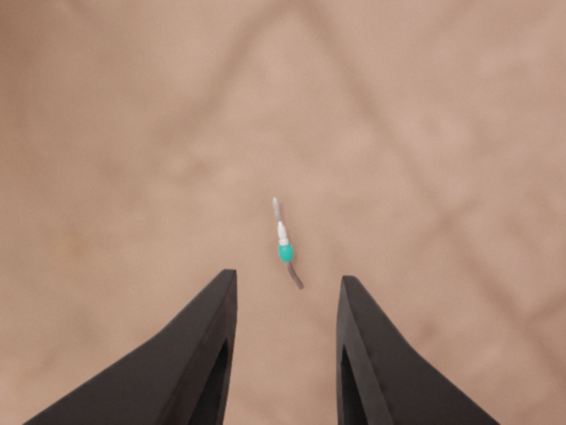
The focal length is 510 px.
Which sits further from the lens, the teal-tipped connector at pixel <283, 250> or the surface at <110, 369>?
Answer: teal-tipped connector at pixel <283, 250>
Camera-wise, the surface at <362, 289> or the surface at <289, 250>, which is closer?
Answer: surface at <362, 289>
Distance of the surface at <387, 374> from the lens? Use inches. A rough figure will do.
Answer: 3
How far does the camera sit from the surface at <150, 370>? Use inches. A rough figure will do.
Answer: 3
